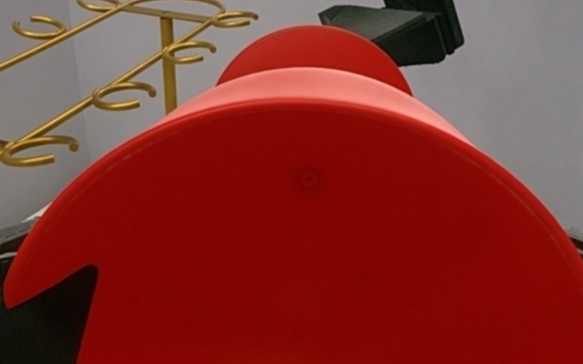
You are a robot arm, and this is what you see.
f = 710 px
Estimate the camera's range to the spot at pixel (114,261). In millimetres, please.

Depth: 141 mm.

From where the camera sits, does the spot at pixel (135,270) lie nearer than the spot at pixel (524,202)?

no

depth check: the spot at pixel (86,296) vs the spot at pixel (274,224), which is farther

Looks like the spot at pixel (274,224).

